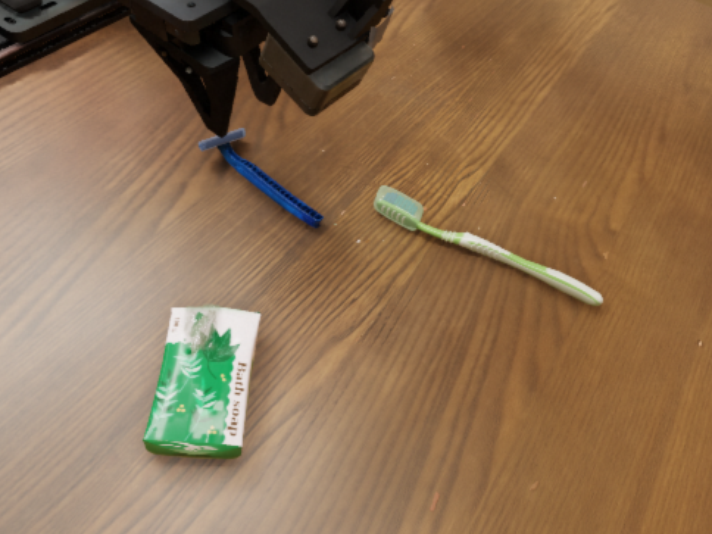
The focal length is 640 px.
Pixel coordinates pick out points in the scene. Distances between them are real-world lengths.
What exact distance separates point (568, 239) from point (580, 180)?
0.247 feet

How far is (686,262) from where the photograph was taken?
52.6 centimetres

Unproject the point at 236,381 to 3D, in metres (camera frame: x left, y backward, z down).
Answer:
(0.069, -0.376, 0.066)

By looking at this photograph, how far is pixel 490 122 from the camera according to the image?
59.3cm

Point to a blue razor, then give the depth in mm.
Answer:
(259, 178), 492 mm

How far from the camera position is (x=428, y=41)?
0.66 meters

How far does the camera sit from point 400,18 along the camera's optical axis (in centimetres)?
67.2

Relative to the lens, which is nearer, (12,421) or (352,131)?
(12,421)

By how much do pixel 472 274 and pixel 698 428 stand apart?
0.613 feet

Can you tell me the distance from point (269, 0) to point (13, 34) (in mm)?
326

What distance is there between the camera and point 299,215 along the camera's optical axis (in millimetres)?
481

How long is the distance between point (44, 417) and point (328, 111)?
1.094 ft

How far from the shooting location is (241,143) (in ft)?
1.73

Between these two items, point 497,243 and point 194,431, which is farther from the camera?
point 497,243

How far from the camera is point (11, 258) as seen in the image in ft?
1.42

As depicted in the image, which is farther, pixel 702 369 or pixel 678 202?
pixel 678 202

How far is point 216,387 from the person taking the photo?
371 mm

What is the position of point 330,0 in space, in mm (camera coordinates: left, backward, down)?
(12, -311, -130)
